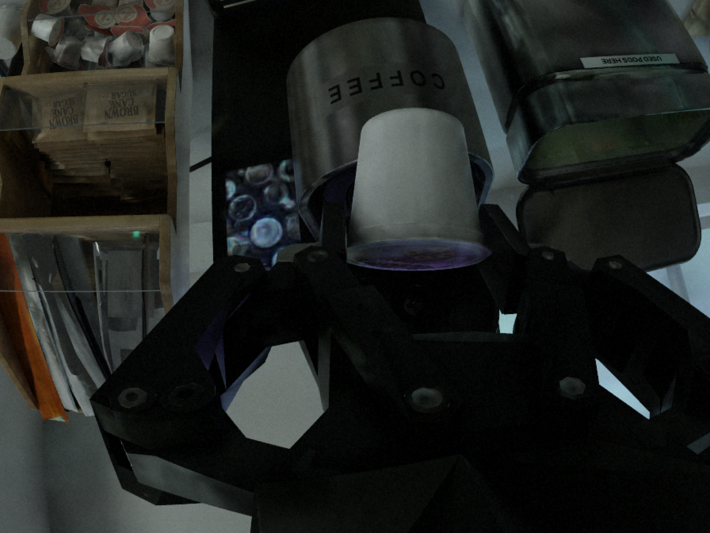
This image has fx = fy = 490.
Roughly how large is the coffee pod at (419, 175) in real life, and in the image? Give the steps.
Real span ≈ 5.5 cm
Opposite edges: (419, 108), (419, 270)
Apparent span = 270 - 108 = 162 px
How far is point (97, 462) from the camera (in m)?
0.841
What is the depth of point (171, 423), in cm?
7.2
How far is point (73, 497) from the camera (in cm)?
80.8
